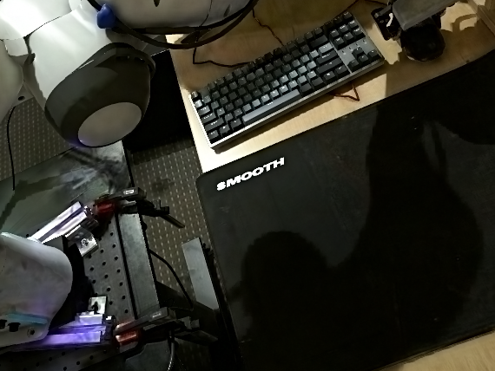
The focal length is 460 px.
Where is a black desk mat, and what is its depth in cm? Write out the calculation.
Pixel: (354, 260)
Edges: (364, 106), (448, 345)
Span in the image = √((448 - 364)² + (345 - 106)²) = 253 px
Actual span ≈ 40.1 cm
Depth = focal length · actual span / span in the image = 460 · 40.1 / 253 = 72.9 cm
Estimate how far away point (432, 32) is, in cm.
80.2
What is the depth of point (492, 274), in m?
0.640
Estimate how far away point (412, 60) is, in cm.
83.4
